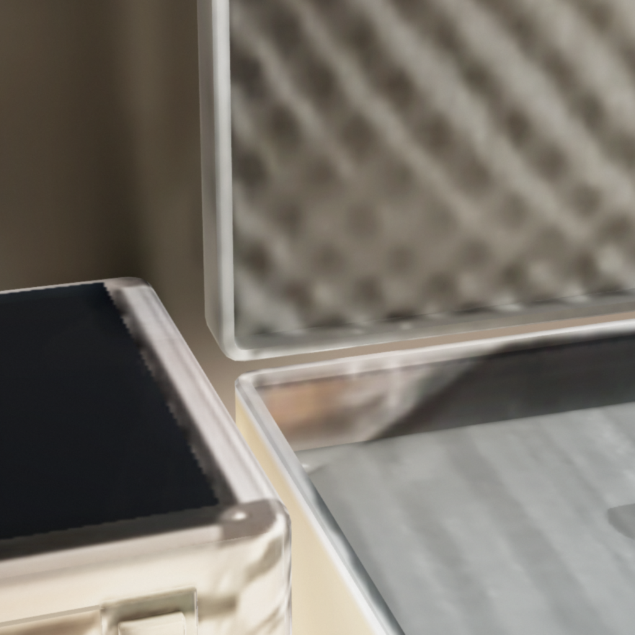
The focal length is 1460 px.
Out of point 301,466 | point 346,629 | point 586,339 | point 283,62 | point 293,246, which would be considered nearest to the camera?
point 346,629

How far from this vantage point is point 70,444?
0.596m

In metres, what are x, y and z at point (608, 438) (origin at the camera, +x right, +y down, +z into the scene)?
(0.164, 0.068, 0.827)

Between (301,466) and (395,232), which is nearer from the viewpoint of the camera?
(301,466)

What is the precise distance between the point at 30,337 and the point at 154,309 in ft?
0.215

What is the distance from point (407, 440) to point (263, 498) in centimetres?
27.6

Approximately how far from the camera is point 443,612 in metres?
0.669

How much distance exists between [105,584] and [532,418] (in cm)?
38.4

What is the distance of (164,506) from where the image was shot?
1.809 feet

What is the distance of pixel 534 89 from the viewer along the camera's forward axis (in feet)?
2.619

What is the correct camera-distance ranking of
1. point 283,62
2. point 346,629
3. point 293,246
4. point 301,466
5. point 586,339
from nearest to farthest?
1. point 346,629
2. point 301,466
3. point 283,62
4. point 293,246
5. point 586,339

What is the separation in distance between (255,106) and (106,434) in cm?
22.2

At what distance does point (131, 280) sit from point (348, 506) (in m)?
0.163

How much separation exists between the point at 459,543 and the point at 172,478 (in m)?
0.205

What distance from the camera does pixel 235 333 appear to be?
0.807m

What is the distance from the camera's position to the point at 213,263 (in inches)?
30.78

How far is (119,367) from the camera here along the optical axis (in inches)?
26.18

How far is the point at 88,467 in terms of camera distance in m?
0.579

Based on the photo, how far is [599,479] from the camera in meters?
0.784

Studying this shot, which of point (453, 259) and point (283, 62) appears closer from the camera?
point (283, 62)

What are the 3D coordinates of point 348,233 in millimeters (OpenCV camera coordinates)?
(17, -46, 802)

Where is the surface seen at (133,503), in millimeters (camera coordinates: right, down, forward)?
(-69, 70, 553)
